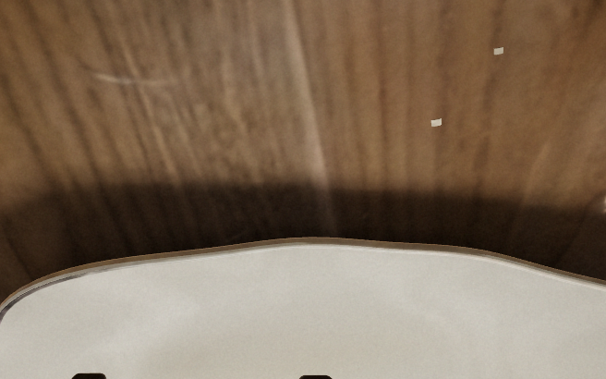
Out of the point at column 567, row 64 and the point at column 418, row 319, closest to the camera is the point at column 567, row 64.
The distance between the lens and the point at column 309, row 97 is 8.8 inches.
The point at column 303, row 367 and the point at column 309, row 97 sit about 5.3 inches from each other.
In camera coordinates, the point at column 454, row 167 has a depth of 9.9 inches.
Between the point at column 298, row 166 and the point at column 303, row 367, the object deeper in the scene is the point at column 303, row 367.
